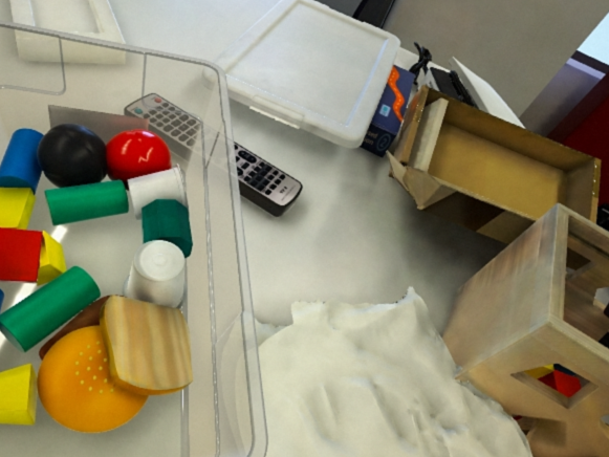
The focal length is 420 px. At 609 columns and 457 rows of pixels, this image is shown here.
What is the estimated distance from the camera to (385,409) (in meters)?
0.310

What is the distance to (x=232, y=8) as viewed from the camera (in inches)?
27.87

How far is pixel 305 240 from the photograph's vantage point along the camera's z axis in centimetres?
43.0

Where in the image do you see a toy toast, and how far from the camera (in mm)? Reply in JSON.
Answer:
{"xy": [137, 352], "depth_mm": 271}

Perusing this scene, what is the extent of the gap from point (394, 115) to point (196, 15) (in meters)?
0.355

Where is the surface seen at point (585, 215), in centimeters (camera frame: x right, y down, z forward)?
(35.9, -1.6, 55.2)

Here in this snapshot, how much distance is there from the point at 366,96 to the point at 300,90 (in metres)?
0.090

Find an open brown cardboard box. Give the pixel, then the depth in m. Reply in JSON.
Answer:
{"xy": [501, 198], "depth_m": 0.575}

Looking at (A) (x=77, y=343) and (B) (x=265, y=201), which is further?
(B) (x=265, y=201)

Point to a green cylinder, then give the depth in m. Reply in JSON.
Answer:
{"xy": [74, 201], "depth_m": 0.330}

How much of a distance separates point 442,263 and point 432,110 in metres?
0.211

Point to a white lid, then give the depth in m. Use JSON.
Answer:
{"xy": [330, 65], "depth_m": 0.584}

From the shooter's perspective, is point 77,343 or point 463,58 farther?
point 463,58

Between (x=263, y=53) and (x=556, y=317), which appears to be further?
(x=263, y=53)

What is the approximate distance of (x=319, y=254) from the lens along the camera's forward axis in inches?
16.72

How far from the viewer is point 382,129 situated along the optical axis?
54.2cm

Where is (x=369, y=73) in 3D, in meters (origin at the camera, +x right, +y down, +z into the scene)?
(0.091, -0.218, 0.600)

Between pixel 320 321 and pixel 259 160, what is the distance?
20.5 cm

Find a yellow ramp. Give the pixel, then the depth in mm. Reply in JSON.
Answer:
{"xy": [13, 401], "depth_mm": 230}

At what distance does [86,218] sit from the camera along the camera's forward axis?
34.2 cm

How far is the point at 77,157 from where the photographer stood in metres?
0.334

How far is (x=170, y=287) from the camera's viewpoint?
304mm
